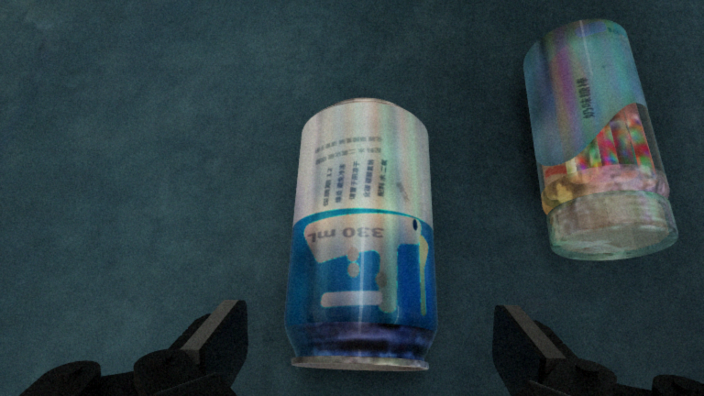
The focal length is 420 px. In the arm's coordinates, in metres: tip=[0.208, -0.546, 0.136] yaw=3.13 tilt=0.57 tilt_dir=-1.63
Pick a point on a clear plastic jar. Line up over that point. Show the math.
Clear plastic jar: at (576, 160)
Going straight down, the gripper lands at: (364, 338)
Gap right in the picture ≈ 0.096 m
Gap up in the picture ≈ 0.077 m
Picture right, in the arm's axes = (cos(yaw), sin(yaw)) = (cos(3.13), sin(3.13)) = (-1.000, 0.012)
Picture up, in the arm's axes = (-sin(yaw), cos(yaw)) = (-0.012, -1.000)
Move = gap right * picture right + gap up * picture up = 0.096 * (-1.000, 0.012) + 0.077 * (-0.012, -1.000) = (-0.097, -0.076) m
Goal = tip + move = (0.208, -0.546) + (-0.097, -0.076) = (0.111, -0.622) m
Length of the move = sqrt((-0.097)^2 + (-0.076)^2) = 0.123 m
Lined up to begin with (within 0.02 m)? 0.123 >= 0.02, so no
